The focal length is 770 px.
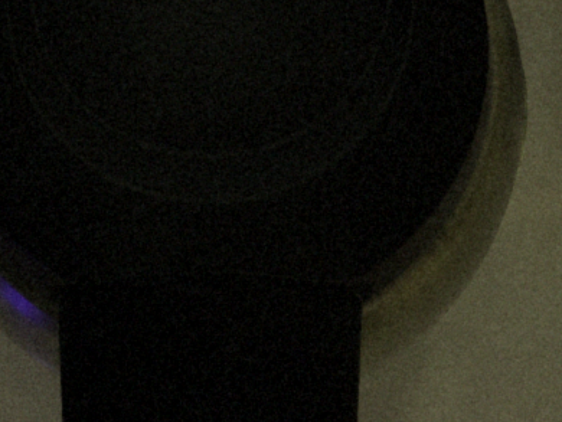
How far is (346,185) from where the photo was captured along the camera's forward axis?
0.349ft

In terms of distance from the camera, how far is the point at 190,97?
107 millimetres

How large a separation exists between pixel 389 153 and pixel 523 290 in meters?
0.232

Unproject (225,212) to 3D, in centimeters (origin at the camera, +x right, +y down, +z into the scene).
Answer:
(-0.8, 0.0, 10.4)

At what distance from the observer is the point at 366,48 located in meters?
0.111

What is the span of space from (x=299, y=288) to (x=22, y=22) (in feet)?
0.179

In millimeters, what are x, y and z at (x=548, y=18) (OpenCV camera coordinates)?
(106, -77, 316)

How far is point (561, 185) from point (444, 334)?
76 mm

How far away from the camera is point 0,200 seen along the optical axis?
10.3cm

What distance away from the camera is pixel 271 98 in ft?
0.355

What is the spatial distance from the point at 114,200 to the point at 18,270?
0.070 ft

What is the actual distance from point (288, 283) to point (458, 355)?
231 mm

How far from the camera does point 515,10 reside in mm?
315

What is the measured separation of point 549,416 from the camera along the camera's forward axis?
325 mm

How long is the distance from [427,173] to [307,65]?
0.073 feet

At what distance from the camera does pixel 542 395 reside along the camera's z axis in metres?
0.324

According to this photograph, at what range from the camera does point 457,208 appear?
4.67 inches

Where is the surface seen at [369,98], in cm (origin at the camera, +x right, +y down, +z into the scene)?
(1.2, -1.6, 10.9)
